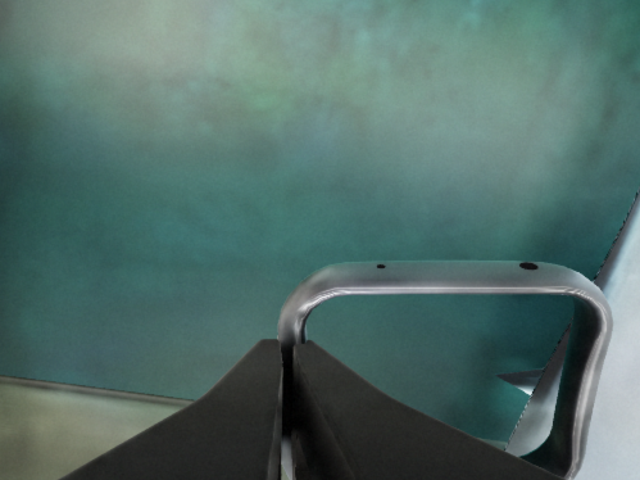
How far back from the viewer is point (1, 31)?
0.132 meters

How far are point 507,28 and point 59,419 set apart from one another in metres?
0.141

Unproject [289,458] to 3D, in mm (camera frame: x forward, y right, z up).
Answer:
(97, -5, -32)

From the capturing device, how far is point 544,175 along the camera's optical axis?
0.156 metres

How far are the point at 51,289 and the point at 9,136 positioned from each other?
0.037 meters

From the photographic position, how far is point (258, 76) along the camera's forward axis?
5.55 inches

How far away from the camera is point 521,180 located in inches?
6.15

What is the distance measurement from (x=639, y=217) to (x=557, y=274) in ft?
0.193

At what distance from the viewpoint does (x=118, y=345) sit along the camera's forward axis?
0.162m

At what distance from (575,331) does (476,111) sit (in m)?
0.066

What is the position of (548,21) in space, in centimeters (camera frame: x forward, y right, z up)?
(14.3, 4.7, 4.6)

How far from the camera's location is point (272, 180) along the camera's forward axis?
150 millimetres

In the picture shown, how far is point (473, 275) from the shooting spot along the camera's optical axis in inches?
3.52

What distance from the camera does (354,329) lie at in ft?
0.547

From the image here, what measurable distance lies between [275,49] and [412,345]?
3.15 inches

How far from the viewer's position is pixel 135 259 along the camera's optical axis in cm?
15.4

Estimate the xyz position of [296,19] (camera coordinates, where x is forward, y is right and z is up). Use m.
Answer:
(0.138, -0.005, 0.046)

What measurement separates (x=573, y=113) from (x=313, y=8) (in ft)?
0.203
